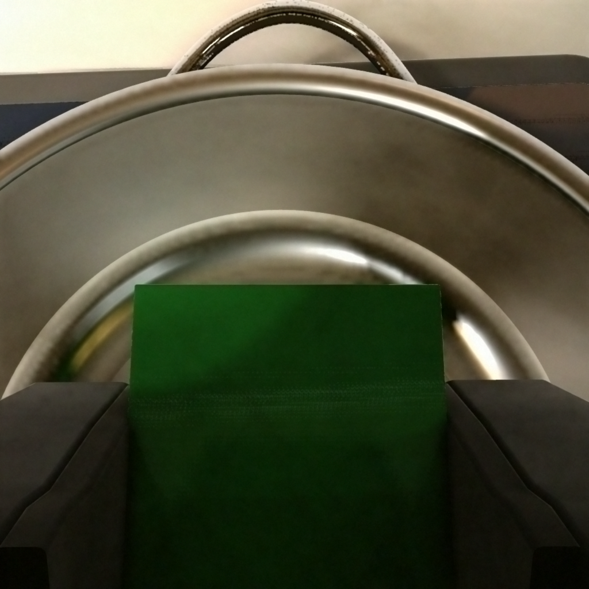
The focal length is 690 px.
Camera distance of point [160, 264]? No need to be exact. ~0.14 m.
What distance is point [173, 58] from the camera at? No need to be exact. ~0.16 m.
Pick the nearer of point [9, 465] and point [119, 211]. Point [9, 465].
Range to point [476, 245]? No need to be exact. ~0.12 m.
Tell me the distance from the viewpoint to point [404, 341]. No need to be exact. ~0.06 m.
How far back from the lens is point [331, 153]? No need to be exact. ~0.11 m.
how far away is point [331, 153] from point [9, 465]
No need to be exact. ~0.08 m.
